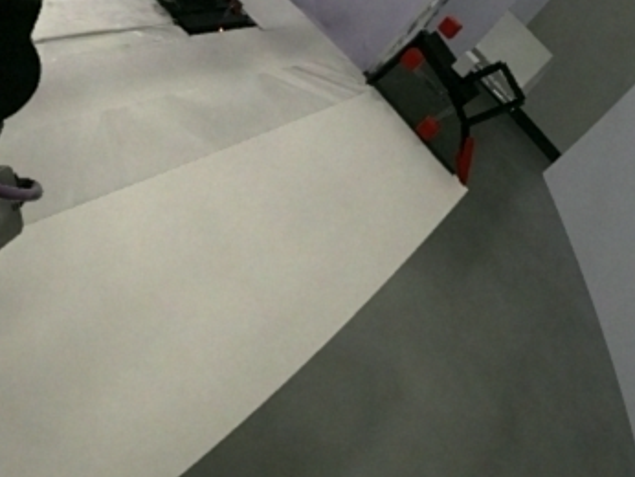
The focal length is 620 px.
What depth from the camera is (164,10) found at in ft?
3.051

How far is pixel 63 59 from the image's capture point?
70.5 cm

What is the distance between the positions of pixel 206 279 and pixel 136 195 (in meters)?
0.121

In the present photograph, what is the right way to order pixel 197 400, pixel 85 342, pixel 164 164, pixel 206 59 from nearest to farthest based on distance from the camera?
pixel 85 342 < pixel 197 400 < pixel 164 164 < pixel 206 59

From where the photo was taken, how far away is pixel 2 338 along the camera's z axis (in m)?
0.466

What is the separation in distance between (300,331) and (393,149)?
0.510 meters

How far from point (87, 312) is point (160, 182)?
0.684 feet

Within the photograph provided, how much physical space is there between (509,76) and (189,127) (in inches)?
24.16

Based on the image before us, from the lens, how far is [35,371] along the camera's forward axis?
1.545 feet

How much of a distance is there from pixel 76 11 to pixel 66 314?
0.486 m

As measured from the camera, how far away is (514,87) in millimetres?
1078

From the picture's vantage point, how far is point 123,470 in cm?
47.4

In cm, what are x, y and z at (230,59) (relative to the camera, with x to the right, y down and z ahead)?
(-13.5, -28.3, 95.0)

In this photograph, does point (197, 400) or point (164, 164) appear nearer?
point (197, 400)

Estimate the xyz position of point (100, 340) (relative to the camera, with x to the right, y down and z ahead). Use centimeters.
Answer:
(-19.0, 9.5, 52.9)

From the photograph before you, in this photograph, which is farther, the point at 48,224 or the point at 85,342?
the point at 48,224

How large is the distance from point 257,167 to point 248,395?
1.101ft

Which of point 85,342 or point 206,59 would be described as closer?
point 85,342

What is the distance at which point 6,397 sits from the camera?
0.441m

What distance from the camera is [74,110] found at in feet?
2.192

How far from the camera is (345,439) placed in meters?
1.704

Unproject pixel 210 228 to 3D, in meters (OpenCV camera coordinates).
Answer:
(-0.122, -0.011, 0.701)

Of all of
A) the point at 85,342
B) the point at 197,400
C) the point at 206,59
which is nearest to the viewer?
the point at 85,342
